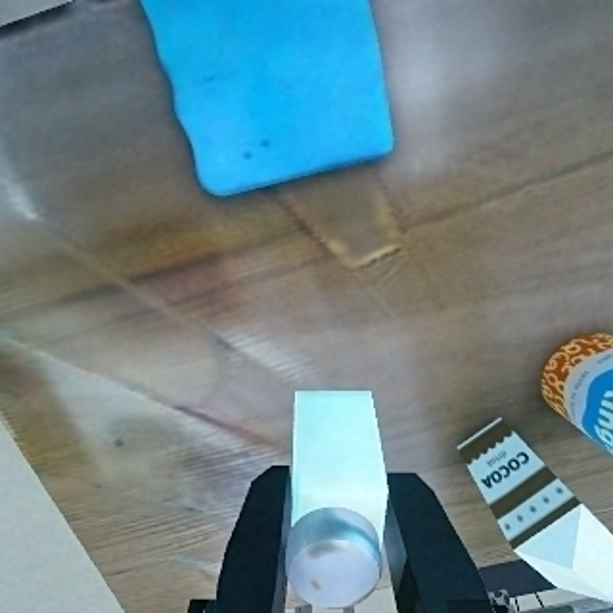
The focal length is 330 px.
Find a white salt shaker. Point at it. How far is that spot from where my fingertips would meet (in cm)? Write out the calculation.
Where the fingertips would meet: pixel (336, 484), depth ≈ 11.3 cm
White salt shaker: pixel (347, 476), depth ≈ 10.4 cm
Forward = object depth - fingertip depth = 10.4 - 11.3 = -0.9 cm
Right of the fingertips ≈ 0.3 cm
Down from the fingertips ≈ -0.8 cm
Straight-line distance = √(forward² + right² + down²) = √((-0.9)² + 0.3² + (-0.8)²) = 1.2 cm
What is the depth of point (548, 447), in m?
0.243
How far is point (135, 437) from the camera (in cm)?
24.0
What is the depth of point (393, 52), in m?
0.176
